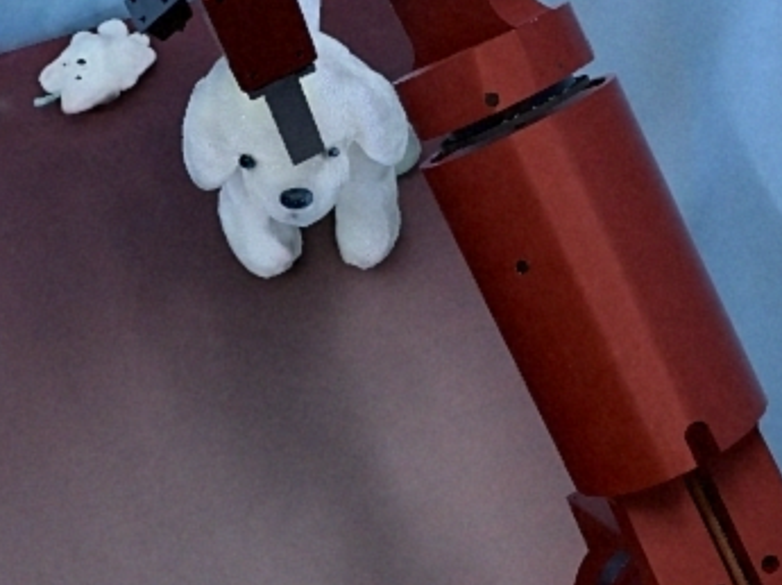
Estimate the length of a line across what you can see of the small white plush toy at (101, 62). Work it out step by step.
True span ≈ 7.2 cm
Edge pixels: (61, 108), (128, 32)
Span in pixels = √((128 − 61)² + (108 − 32)²) = 101 px
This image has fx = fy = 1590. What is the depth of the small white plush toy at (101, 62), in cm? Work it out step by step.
Depth = focal length × true span ÷ span in pixels = 1590 × 7.2 ÷ 101 = 113.3 cm
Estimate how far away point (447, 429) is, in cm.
102.4
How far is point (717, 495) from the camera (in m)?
0.494
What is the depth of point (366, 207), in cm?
103.7
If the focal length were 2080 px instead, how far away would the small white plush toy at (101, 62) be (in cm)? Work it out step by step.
Depth = focal length × true span ÷ span in pixels = 2080 × 7.2 ÷ 101 = 148.3 cm
